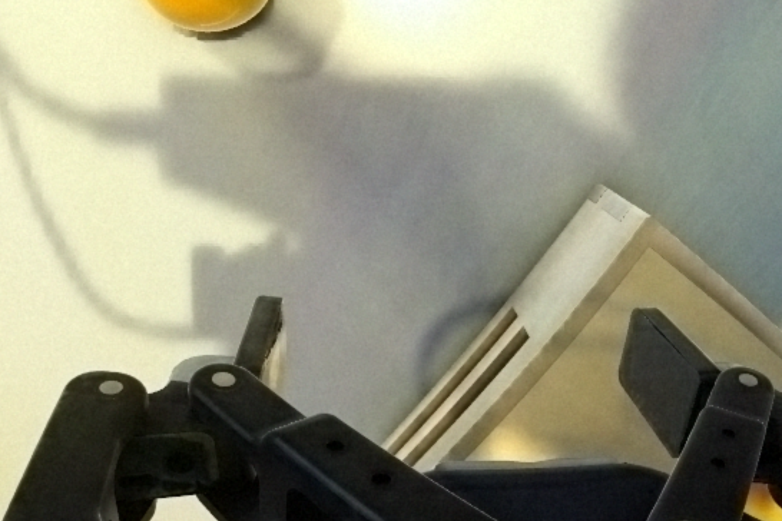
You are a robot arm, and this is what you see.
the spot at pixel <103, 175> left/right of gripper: left
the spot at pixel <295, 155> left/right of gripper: left
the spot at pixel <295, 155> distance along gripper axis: 4.5 inches
